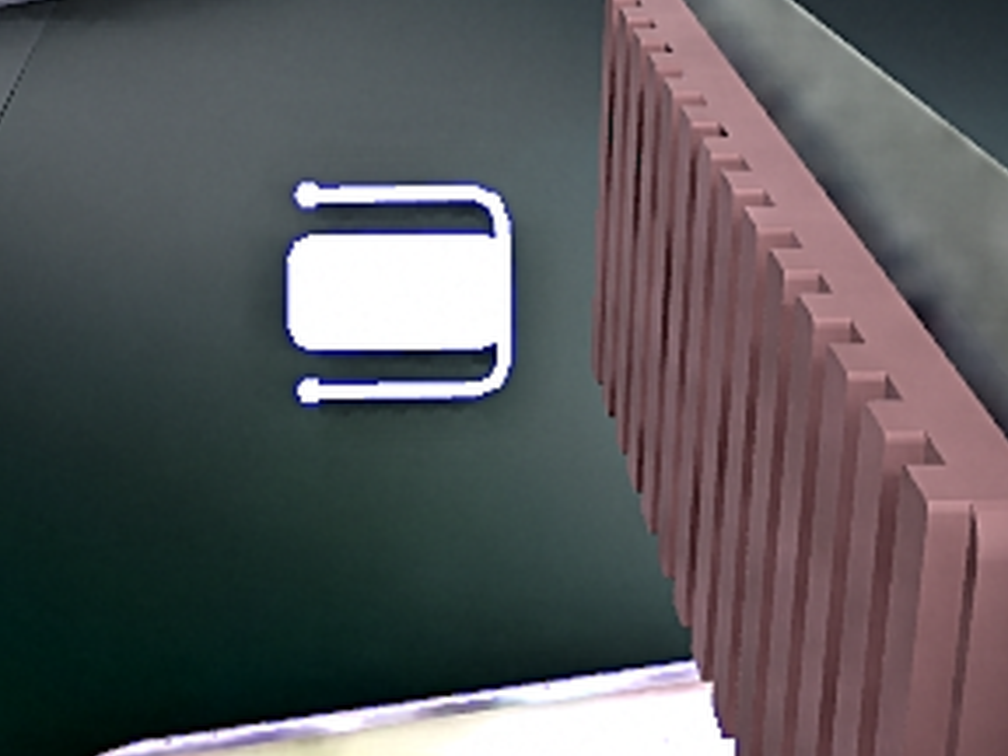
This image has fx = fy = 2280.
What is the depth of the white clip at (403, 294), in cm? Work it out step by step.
Physical size ≈ 2.0 cm
Edges: (291, 294), (510, 294)
Apparent size = 510 − 291 = 219 px
Depth = focal length × physical size ÷ apparent size = 2280 × 2.0 ÷ 219 = 20.8 cm
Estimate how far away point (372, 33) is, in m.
0.216
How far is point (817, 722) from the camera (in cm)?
6.7
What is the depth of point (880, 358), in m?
0.064
